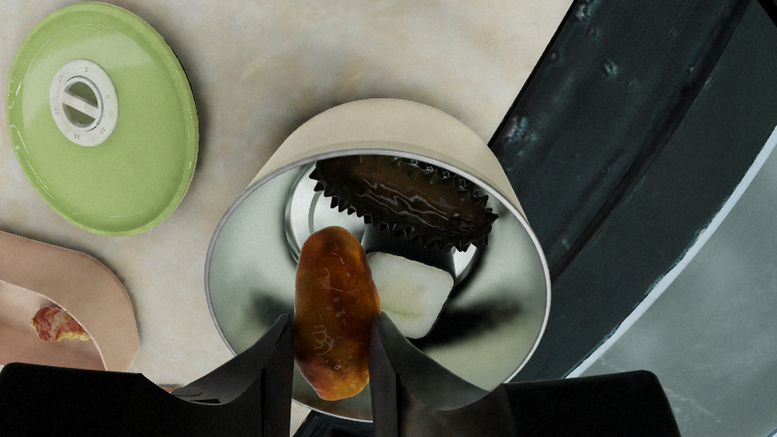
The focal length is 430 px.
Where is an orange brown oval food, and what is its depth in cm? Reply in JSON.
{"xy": [331, 315], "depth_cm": 13.5}
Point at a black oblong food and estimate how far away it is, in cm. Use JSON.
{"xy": [380, 195], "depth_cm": 14.9}
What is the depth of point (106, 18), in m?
0.13
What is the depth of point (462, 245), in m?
0.16
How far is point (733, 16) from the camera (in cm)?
11.0
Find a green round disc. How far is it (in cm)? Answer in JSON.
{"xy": [125, 120], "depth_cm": 16.4}
